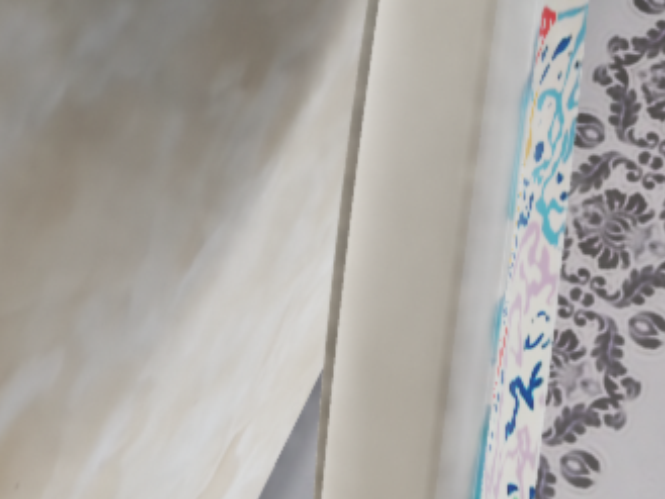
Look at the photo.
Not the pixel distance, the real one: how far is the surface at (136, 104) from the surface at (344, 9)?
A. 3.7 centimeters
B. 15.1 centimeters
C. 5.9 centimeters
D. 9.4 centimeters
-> D.
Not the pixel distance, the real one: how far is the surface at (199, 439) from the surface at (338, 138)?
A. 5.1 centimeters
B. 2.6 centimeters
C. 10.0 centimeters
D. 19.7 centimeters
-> C.
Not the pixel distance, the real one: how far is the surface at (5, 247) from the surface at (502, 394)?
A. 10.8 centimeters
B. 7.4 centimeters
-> A.
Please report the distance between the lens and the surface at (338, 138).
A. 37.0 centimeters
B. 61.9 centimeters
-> A.
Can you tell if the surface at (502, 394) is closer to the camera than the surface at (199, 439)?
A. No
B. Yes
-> B.
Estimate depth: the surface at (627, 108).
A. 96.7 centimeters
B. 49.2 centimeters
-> B.
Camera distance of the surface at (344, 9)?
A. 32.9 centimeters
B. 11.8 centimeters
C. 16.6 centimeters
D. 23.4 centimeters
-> A.
